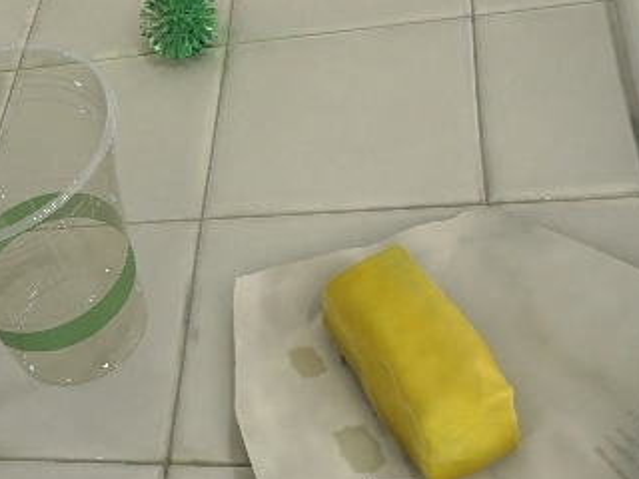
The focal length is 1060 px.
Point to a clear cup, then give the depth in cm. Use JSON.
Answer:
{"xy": [32, 152], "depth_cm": 39.0}

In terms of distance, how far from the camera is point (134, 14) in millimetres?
542

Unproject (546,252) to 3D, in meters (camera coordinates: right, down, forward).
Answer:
(0.075, 0.003, 0.400)

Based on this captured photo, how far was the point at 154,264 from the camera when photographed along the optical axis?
43.2 centimetres

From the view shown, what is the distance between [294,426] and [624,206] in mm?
148

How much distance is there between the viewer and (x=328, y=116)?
1.546 ft

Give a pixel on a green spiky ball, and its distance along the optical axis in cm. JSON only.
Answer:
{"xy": [176, 4], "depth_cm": 49.3}

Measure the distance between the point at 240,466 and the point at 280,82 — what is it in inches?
7.47

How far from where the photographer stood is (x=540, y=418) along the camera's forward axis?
0.366 metres

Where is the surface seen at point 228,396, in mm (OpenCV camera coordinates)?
(-33, 56, 388)

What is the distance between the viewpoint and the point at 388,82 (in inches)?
18.85

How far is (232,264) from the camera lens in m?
0.426

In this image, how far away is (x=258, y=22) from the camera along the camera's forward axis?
20.49 inches

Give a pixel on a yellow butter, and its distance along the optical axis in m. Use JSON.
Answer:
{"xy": [400, 360], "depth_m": 0.350}

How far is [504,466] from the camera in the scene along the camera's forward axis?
1.168 feet
